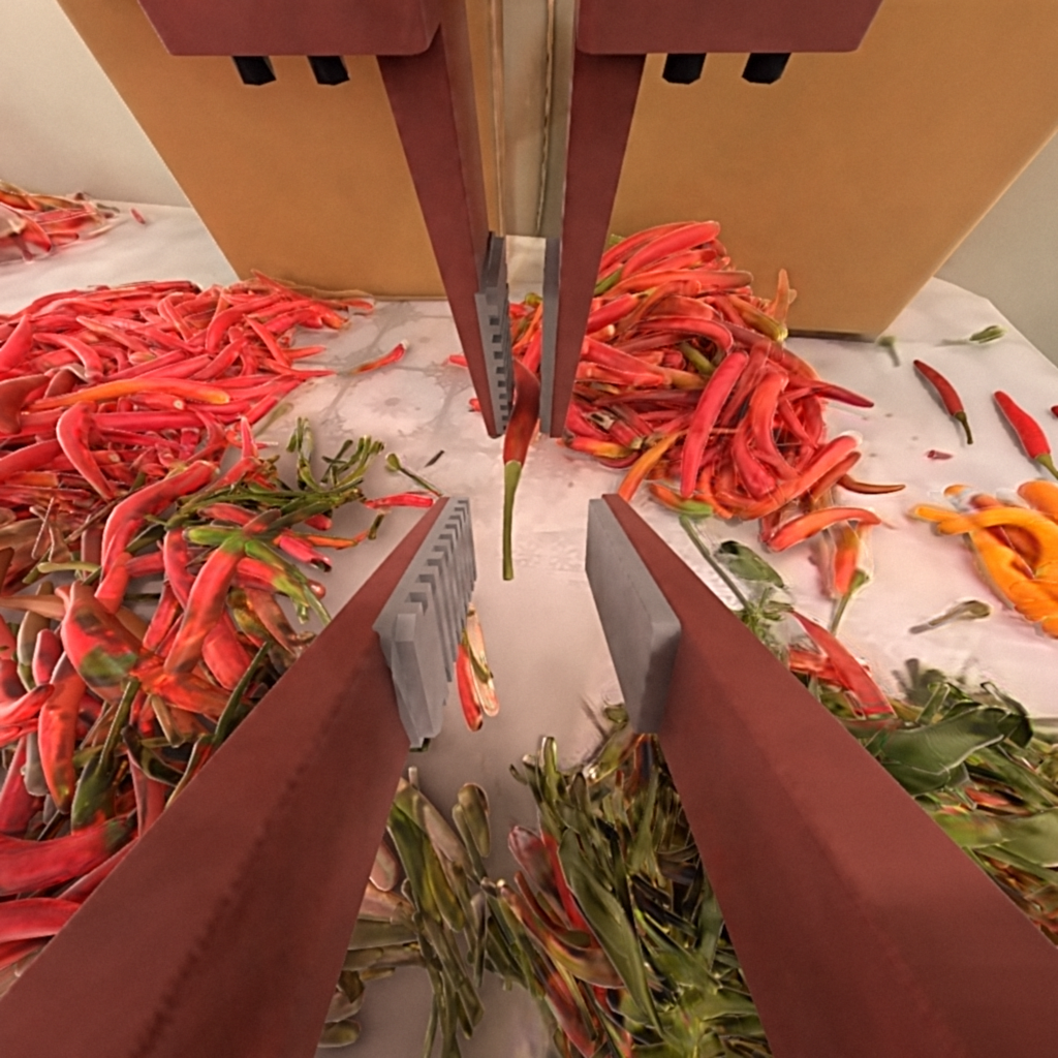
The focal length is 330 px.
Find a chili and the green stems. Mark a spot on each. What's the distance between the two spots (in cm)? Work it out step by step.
Chili: at (787, 538), depth ≈ 17.6 cm
Green stems: at (435, 909), depth ≈ 10.6 cm
Gap in the image plane ≈ 20.2 cm
Depth gap = 17.6 - 10.6 = 7.0 cm
Straight-line distance = √(gap in the image plane² + depth gap²) = √(20.2² + 7.0²) = 21.4 cm
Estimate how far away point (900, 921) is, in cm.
1.6
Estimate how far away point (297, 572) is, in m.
0.159
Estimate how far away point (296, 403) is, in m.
0.251
